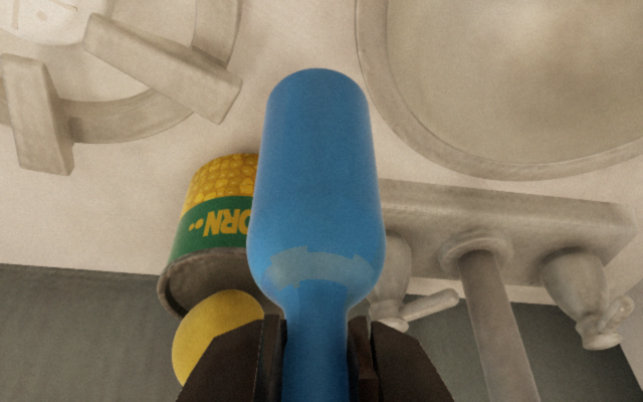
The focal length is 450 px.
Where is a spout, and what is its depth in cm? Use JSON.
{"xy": [504, 372], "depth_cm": 17.7}
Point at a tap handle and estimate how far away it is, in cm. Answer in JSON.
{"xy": [580, 297], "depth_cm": 21.1}
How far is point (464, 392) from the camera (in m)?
0.250
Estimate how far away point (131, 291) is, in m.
0.263
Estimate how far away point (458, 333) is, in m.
0.275
